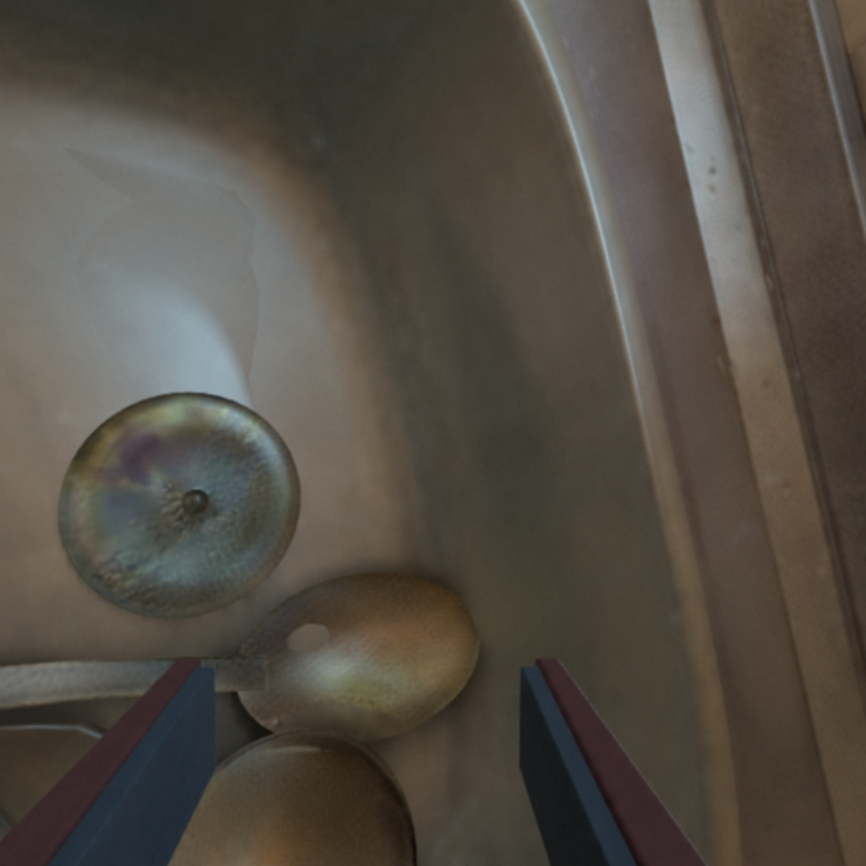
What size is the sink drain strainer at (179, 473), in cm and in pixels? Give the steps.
Actual size ≈ 8.4 cm
Opposite edges: (179, 392), (179, 618)
Size in pixels = 618 - 392 = 226 px
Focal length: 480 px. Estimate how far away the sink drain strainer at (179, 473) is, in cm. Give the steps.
Depth = focal length * actual size / size in pixels = 480 * 8.4 / 226 = 17.8 cm
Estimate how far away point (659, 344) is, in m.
0.16
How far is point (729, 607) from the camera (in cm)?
16.0
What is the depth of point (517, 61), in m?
0.16
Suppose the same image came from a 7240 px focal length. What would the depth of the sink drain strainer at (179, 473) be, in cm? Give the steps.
Depth = focal length * actual size / size in pixels = 7240 * 8.4 / 226 = 269.1 cm
